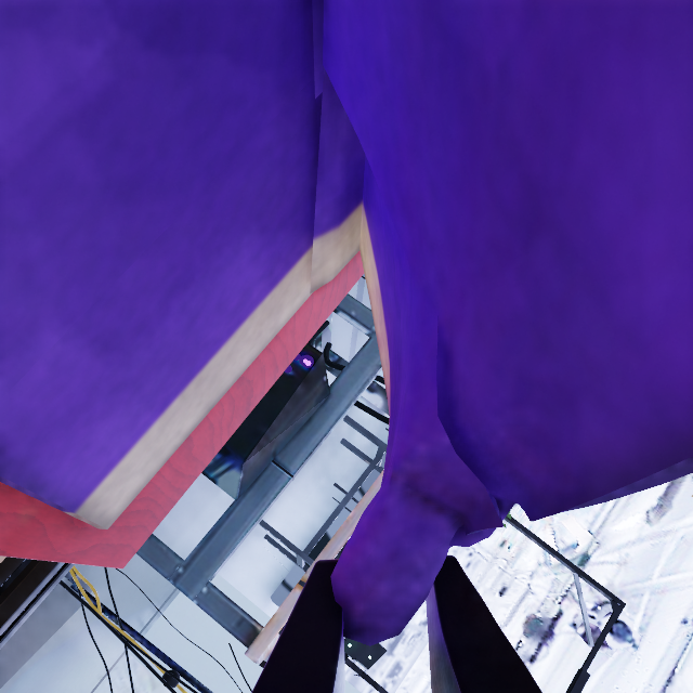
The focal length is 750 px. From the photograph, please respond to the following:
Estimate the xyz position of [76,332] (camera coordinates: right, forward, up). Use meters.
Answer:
(-0.037, 0.104, 0.002)

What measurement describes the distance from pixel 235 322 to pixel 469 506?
7.8 centimetres

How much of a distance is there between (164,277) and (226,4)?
0.139 ft

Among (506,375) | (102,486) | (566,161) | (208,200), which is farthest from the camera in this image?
(102,486)

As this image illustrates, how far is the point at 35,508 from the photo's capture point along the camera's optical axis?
0.138 meters

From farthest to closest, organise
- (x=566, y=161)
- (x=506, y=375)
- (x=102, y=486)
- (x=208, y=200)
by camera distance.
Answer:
(x=102, y=486) → (x=208, y=200) → (x=506, y=375) → (x=566, y=161)

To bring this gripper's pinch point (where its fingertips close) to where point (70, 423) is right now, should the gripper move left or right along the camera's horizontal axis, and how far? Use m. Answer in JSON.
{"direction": "left", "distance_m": 0.050}

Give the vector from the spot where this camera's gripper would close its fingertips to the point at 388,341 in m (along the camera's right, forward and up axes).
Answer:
(0.001, 0.034, 0.034)

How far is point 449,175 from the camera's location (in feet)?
0.261

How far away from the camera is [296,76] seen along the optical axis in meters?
0.112

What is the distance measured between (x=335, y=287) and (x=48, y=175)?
138 mm

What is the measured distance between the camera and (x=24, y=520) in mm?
137

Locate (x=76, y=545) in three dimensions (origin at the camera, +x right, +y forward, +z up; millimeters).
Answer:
(-60, 166, -44)

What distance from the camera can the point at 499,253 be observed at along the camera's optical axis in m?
0.073

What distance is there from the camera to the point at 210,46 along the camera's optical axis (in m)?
0.090

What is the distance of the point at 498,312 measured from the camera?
77mm

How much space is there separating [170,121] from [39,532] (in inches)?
3.57

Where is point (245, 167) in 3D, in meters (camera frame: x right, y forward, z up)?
(-0.016, 0.116, 0.028)

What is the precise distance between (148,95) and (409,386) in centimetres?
4.6

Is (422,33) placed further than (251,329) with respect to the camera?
No

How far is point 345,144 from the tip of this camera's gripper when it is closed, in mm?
72

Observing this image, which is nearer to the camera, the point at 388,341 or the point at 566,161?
the point at 566,161

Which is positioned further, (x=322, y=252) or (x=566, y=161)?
(x=322, y=252)

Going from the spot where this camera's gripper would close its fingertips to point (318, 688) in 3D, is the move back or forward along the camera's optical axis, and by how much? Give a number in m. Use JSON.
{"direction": "back", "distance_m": 0.026}

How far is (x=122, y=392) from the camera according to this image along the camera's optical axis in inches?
5.03

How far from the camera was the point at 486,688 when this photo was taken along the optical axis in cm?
8.7

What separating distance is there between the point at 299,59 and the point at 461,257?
0.155 feet
